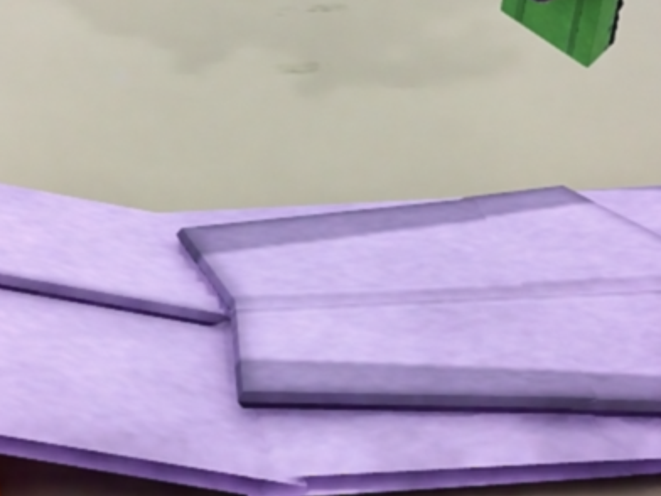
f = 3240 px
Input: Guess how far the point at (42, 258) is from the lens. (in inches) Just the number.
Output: 29.6
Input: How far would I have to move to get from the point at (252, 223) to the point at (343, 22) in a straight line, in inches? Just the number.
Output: 8.1
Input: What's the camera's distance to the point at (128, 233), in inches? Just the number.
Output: 31.0
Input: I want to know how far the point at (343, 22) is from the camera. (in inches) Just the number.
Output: 38.9
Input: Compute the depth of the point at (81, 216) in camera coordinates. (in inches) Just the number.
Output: 31.1
